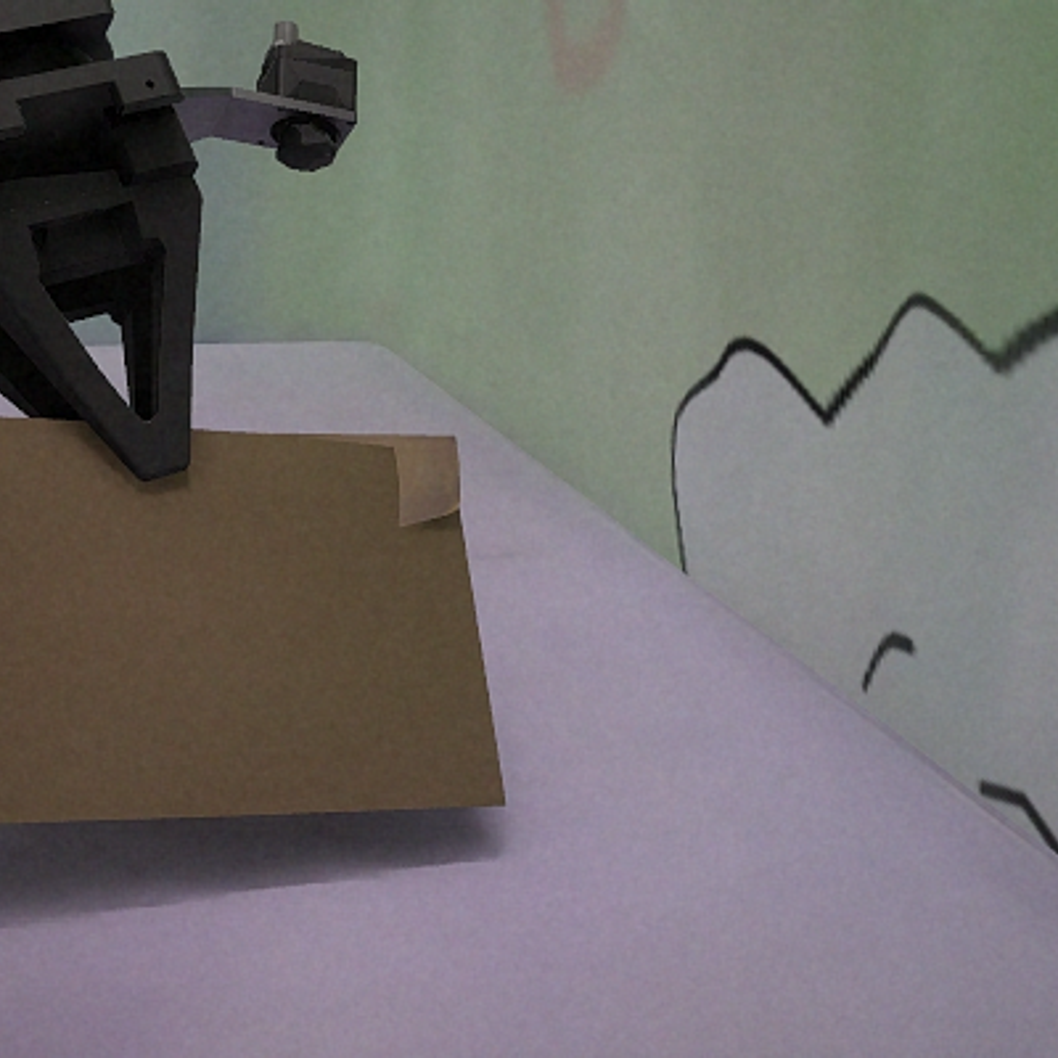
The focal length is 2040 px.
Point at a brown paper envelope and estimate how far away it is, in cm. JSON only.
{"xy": [313, 636], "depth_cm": 55.5}
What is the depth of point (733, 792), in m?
0.61
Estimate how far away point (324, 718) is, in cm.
54.7
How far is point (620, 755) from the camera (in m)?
0.63
